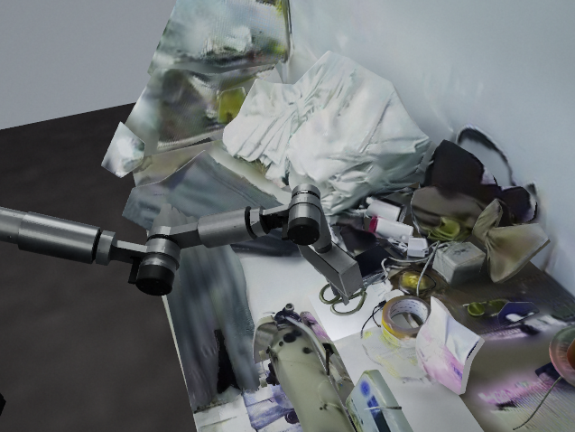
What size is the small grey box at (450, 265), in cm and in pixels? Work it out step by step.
Physical size ≈ 12.7 cm
Opposite edges: (432, 270), (484, 257)
Apparent size = sqrt((484 - 432)^2 + (270 - 257)^2) = 54 px
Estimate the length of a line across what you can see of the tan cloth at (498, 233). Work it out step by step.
Physical size ≈ 15.6 cm
Opposite edges: (480, 214), (526, 263)
Apparent size = sqrt((526 - 480)^2 + (263 - 214)^2) = 67 px
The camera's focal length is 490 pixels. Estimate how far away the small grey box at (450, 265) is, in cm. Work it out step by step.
Depth = focal length * physical size / apparent size = 490 * 12.7 / 54 = 115.2 cm
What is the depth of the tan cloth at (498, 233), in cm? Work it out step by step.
Depth = focal length * physical size / apparent size = 490 * 15.6 / 67 = 114.1 cm
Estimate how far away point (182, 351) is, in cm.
106.8
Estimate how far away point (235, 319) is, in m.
1.12
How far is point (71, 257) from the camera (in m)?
0.82
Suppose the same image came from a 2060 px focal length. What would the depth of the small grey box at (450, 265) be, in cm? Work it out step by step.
Depth = focal length * physical size / apparent size = 2060 * 12.7 / 54 = 484.5 cm
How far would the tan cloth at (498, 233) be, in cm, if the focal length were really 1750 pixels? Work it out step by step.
Depth = focal length * physical size / apparent size = 1750 * 15.6 / 67 = 407.5 cm
